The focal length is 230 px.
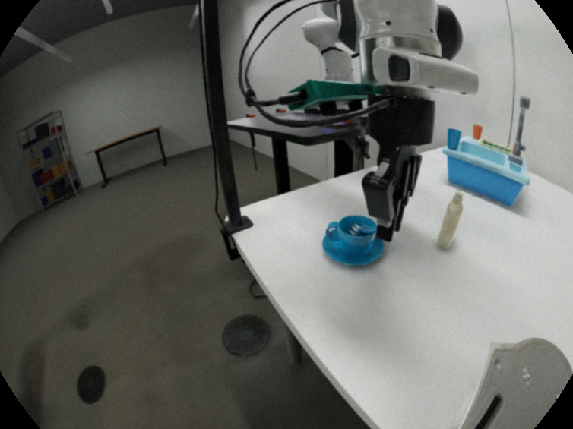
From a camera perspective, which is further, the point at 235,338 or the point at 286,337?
the point at 235,338

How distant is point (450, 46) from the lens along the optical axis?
0.176m

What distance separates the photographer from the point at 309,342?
0.217 m

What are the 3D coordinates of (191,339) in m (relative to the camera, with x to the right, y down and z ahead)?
(-0.436, 0.573, 0.858)

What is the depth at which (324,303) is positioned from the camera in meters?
0.263

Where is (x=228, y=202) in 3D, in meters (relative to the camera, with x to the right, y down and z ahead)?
(-0.104, -0.022, 0.396)

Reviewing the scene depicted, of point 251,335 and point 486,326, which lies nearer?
point 486,326

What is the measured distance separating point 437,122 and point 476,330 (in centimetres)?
120.7

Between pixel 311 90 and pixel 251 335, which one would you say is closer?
pixel 311 90

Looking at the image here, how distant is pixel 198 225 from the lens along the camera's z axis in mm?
1721

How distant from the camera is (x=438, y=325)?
0.664 feet

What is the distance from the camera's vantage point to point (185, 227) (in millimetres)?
1718

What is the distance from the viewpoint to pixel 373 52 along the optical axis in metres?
0.154

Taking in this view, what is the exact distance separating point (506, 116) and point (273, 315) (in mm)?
1466

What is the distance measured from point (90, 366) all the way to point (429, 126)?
147.1 centimetres

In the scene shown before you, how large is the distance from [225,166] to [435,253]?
0.377 metres

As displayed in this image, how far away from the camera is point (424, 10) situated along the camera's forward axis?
0.113 meters
